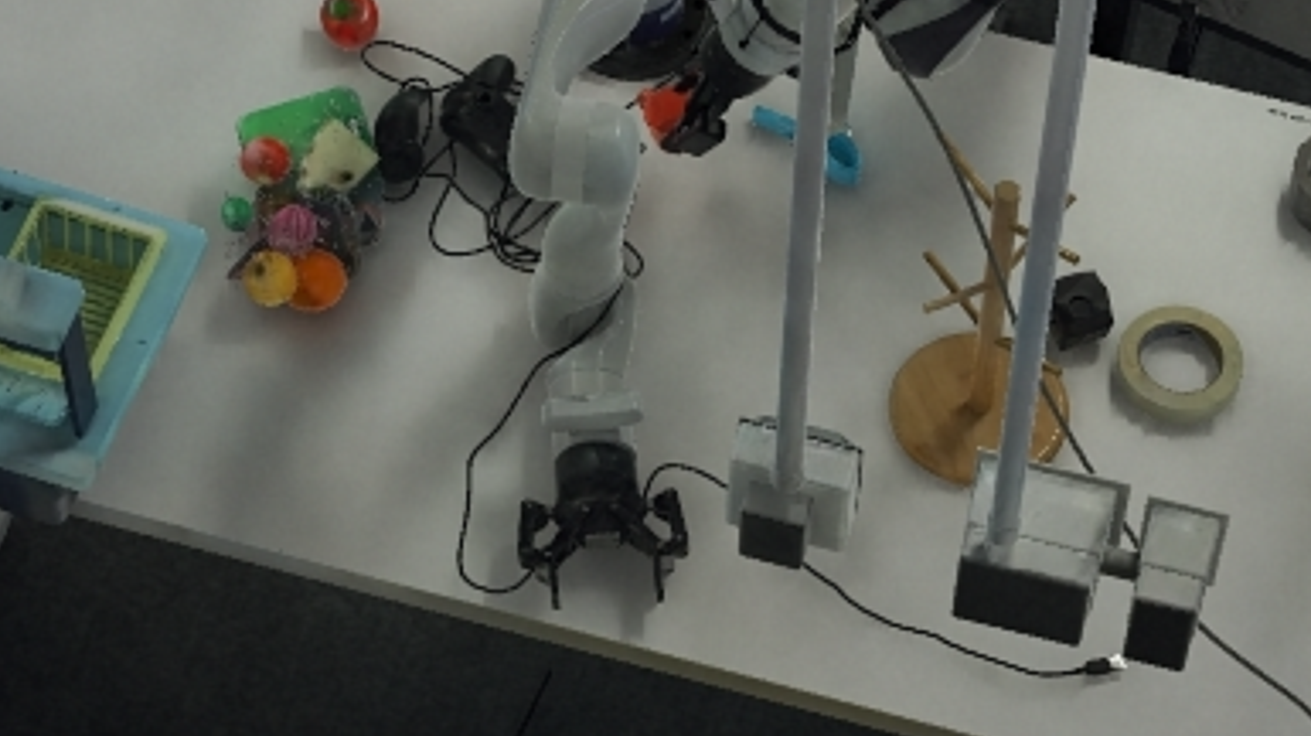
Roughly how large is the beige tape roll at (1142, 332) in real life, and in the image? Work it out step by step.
Physical size ~ 11.6 cm
Edge pixels: (1116, 362), (1242, 362)
Apparent size = 1242 - 1116 = 126 px
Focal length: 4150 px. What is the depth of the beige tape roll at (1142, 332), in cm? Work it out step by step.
Distance = focal length * physical size / apparent size = 4150 * 11.6 / 126 = 382.1 cm
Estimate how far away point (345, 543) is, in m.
3.739
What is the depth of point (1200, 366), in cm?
385.6
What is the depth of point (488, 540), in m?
3.743
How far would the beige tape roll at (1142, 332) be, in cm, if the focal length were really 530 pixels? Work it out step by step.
Distance = focal length * physical size / apparent size = 530 * 11.6 / 126 = 48.8 cm
